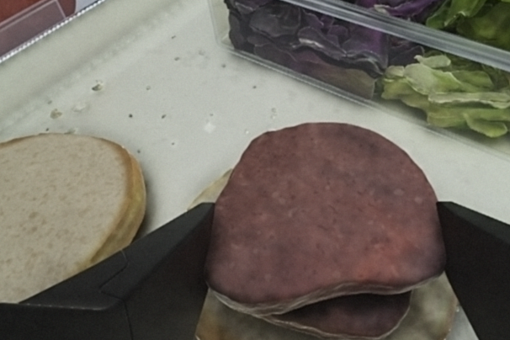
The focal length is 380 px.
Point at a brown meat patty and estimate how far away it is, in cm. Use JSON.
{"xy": [316, 241], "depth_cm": 9.6}
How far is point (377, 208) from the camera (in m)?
0.102
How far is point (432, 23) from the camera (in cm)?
19.9
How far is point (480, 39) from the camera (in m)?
0.174
